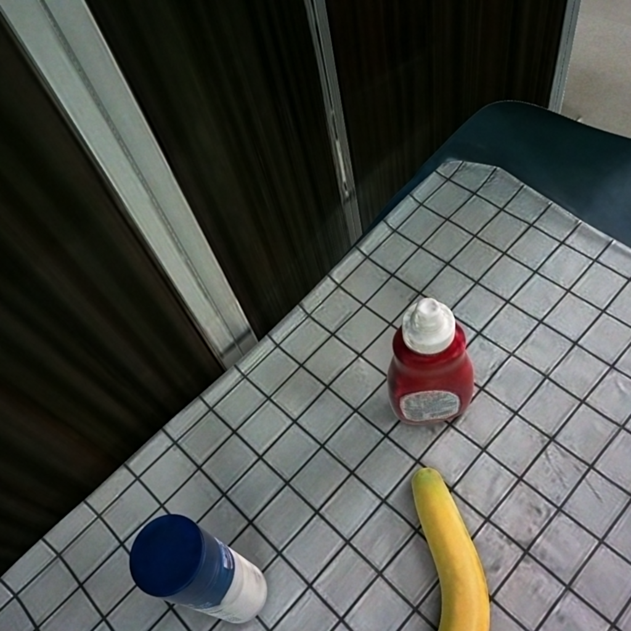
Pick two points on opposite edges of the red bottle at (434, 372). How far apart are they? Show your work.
True span ≈ 7.2 cm
Endpoints: (387, 376), (473, 370)
Span in pixels = √((473 - 387)² + (376 - 370)²) = 86 px
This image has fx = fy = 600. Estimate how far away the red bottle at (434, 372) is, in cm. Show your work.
Depth = focal length · true span / span in pixels = 600 · 7.2 / 86 = 50.2 cm
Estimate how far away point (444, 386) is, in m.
0.494
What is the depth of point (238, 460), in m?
0.578
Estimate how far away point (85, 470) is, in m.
0.670
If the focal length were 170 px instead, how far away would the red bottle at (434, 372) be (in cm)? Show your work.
Depth = focal length · true span / span in pixels = 170 · 7.2 / 86 = 14.2 cm
